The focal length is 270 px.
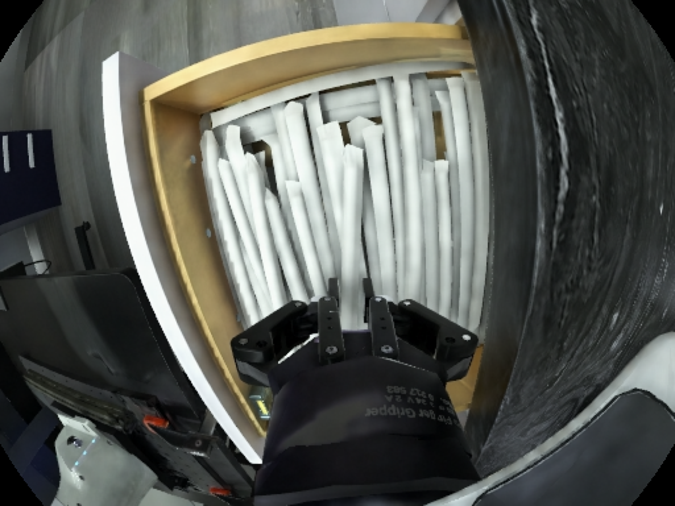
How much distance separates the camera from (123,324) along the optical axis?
201mm

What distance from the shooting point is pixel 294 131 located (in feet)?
0.62

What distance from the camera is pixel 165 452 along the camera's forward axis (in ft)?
0.87

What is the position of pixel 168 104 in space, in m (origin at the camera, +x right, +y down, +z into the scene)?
(-0.132, -0.116, 0.156)

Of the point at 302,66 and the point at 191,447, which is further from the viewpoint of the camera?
the point at 191,447

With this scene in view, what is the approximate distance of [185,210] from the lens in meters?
0.18

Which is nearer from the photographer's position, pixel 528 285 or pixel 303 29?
pixel 528 285

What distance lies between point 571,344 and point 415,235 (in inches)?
5.75

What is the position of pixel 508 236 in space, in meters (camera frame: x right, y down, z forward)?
(0.090, -0.009, 0.120)

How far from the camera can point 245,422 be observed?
0.23 metres

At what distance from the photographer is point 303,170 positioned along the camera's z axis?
7.85 inches

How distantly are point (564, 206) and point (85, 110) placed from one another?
165.4 cm

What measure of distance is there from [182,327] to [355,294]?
0.14 metres

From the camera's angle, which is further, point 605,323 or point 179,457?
point 179,457

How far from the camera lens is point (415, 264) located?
215 mm

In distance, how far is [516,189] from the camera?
106 mm

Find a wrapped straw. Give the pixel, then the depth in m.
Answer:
(350, 204), 0.197 m

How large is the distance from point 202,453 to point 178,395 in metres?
0.07
